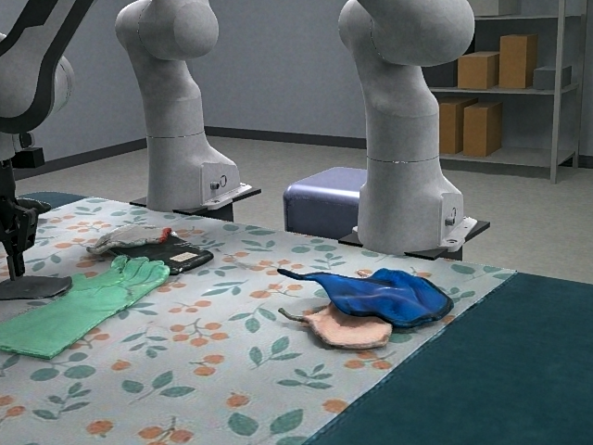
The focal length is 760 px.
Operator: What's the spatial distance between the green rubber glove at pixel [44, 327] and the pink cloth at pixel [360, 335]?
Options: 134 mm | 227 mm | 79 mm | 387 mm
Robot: 387 mm
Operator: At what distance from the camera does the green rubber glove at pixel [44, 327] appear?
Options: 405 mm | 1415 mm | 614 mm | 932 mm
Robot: 932 mm
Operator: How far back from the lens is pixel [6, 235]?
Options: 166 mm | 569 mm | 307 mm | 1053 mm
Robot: 1053 mm
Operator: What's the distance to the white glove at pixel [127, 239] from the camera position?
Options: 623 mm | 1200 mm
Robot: 1200 mm
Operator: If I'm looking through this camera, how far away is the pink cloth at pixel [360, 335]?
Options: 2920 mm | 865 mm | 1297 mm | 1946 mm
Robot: 865 mm
